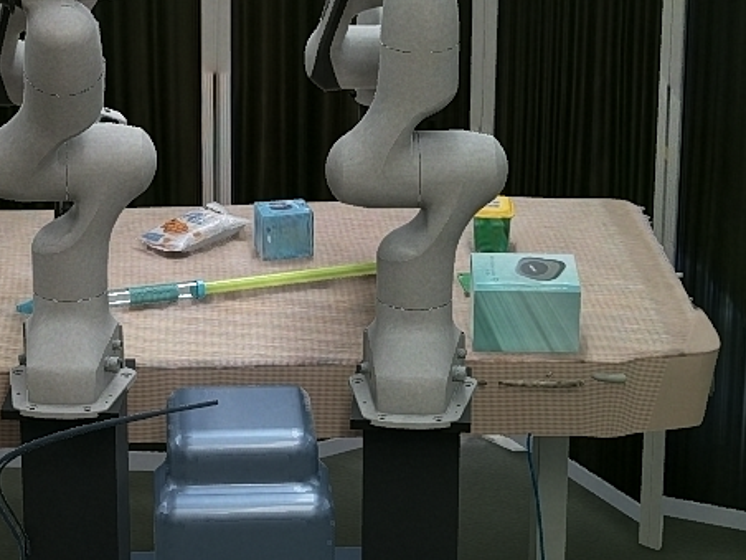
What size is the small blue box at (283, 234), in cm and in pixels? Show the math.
True span: about 10.1 cm
Opposite edges: (283, 199), (283, 258)
Span in the image = 258 - 199 = 59 px
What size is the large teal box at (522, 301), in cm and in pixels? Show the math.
True span: about 17.0 cm
Opposite edges: (469, 301), (580, 303)
Span in the image = sqrt((580 - 469)^2 + (303 - 301)^2) = 111 px
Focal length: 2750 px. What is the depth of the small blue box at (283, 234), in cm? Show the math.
Depth = focal length * true span / span in the image = 2750 * 10.1 / 59 = 470.8 cm
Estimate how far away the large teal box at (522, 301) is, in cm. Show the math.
Depth = focal length * true span / span in the image = 2750 * 17.0 / 111 = 421.2 cm
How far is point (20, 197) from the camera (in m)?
3.92
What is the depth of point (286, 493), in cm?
379.6
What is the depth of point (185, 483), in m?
3.81
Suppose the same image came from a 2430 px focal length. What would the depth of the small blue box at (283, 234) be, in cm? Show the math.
Depth = focal length * true span / span in the image = 2430 * 10.1 / 59 = 416.0 cm
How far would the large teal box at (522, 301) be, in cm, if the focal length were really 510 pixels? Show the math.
Depth = focal length * true span / span in the image = 510 * 17.0 / 111 = 78.1 cm
